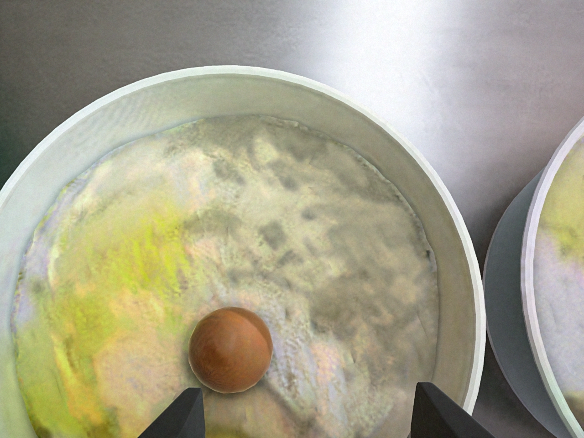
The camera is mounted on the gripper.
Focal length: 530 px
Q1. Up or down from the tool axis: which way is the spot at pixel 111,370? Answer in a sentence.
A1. For pointing at the spot at pixel 111,370, the required vertical shift in the tool frame is down.

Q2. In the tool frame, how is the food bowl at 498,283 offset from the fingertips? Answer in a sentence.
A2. In the end effector's own frame, reaching the food bowl at 498,283 takes a move of 7.6 centimetres to the right, 2.7 centimetres down and 9.4 centimetres forward.

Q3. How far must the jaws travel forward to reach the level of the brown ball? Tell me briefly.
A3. 4.2 centimetres in the pointing direction.

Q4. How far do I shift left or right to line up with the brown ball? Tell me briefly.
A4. Maybe 2.6 centimetres to the left.

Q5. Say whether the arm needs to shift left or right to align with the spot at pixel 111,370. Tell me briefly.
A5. Should be left.

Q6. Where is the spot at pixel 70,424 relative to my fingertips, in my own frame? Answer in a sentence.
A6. The move is 7.5 centimetres to the left, 5.2 centimetres down and 4.6 centimetres forward.

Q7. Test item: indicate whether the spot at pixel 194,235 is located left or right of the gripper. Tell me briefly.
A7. Going by the photo, left.

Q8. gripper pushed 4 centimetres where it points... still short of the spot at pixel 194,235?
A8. yep

